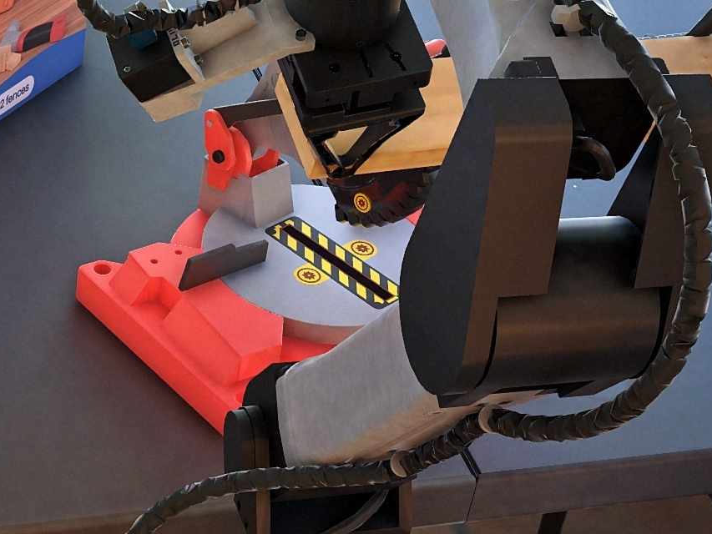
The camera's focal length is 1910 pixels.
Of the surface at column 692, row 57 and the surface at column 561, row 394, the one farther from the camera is the surface at column 692, row 57.
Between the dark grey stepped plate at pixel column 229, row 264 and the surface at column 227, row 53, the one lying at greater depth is the dark grey stepped plate at pixel column 229, row 264.
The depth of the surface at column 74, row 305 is 120.1 centimetres.
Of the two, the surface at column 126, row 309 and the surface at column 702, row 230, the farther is the surface at column 126, row 309.
